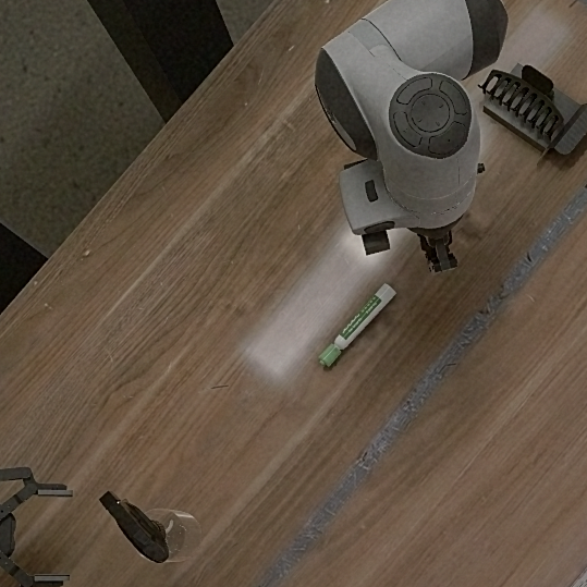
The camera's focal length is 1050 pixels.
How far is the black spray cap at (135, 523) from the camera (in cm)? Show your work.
True size ≈ 9.4 cm
Endpoints: (105, 493), (168, 556)
Apparent size = √((168 − 105)² + (556 − 493)²) = 89 px
Distance from the camera = focal length × true size ÷ apparent size = 1050 × 9.4 ÷ 89 = 110.9 cm
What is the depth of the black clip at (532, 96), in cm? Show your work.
True size ≈ 10.4 cm
Endpoints: (493, 69), (564, 119)
Apparent size = √((564 − 493)² + (119 − 69)²) = 87 px
Distance from the camera = focal length × true size ÷ apparent size = 1050 × 10.4 ÷ 87 = 125.5 cm
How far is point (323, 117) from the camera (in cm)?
131.6
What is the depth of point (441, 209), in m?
0.98
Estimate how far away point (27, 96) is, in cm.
235.0
